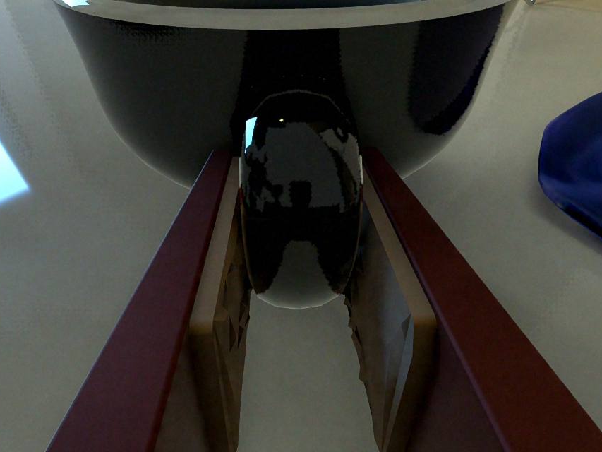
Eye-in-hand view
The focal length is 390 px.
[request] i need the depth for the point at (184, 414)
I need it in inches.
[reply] 1.2
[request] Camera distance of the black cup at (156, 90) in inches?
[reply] 2.6
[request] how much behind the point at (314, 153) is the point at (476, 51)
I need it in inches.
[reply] 1.1
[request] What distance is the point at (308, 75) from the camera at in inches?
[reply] 2.4
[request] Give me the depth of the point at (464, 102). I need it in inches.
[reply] 3.2
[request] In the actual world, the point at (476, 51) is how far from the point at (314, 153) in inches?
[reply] 1.9
